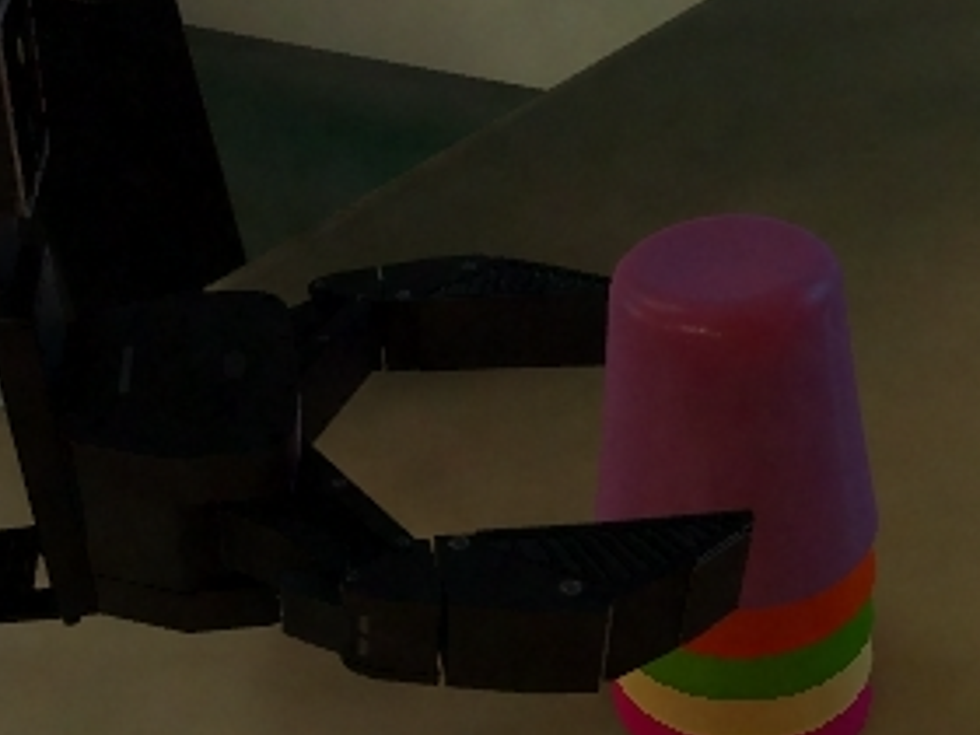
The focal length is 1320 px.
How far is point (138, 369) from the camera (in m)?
0.33
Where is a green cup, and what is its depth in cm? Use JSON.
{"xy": [792, 680], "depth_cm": 36.2}
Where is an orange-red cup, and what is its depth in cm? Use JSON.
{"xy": [820, 624], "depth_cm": 35.4}
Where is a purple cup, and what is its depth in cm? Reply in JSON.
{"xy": [705, 418], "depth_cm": 32.2}
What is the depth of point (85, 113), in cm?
87.4
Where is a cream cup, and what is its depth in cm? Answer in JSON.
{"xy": [698, 722], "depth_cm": 37.8}
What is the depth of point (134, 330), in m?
0.35
